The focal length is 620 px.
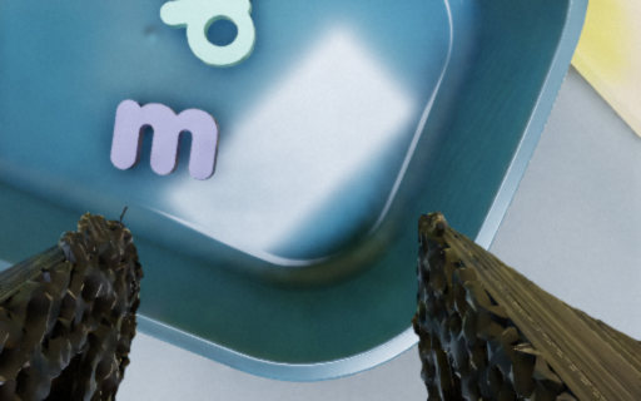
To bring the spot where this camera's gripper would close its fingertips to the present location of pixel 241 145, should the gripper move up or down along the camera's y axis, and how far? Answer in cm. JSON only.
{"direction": "up", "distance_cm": 2.9}

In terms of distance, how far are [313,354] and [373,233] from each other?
0.07 metres

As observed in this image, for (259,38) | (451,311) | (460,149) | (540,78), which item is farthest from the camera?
(259,38)

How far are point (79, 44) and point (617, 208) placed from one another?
21.0 centimetres

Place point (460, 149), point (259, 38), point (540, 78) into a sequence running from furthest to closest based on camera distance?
point (259, 38) → point (460, 149) → point (540, 78)

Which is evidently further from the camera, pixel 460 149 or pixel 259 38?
pixel 259 38

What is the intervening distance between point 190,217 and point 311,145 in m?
0.05

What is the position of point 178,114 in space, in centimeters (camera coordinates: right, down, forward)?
(-5.2, -3.2, 22.7)

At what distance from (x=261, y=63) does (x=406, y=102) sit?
0.06 metres

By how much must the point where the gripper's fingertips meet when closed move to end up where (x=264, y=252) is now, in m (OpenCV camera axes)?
(-0.013, 0.011, 0.129)

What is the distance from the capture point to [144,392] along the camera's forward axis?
0.774 feet

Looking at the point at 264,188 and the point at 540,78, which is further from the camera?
the point at 264,188

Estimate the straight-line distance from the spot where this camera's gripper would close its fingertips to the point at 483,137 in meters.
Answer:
0.11

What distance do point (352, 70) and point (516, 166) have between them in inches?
3.21

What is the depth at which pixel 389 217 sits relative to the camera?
0.752 feet

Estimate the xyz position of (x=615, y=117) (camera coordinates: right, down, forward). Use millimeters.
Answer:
(111, -31, 232)

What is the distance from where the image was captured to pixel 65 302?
76 mm

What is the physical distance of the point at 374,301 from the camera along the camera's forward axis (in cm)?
19.7

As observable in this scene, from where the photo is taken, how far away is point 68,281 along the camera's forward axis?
0.07 m

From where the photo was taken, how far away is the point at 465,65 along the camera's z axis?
0.736 feet

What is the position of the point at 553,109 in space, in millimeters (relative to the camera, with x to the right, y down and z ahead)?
(88, -34, 232)

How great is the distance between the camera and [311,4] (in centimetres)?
22.6

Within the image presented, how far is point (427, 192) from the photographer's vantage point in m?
0.22

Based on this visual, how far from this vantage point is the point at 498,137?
0.18m

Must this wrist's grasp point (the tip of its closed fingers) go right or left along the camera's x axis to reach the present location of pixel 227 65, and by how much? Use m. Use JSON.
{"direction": "left", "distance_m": 0.026}

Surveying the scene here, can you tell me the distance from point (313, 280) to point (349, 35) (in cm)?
9.1
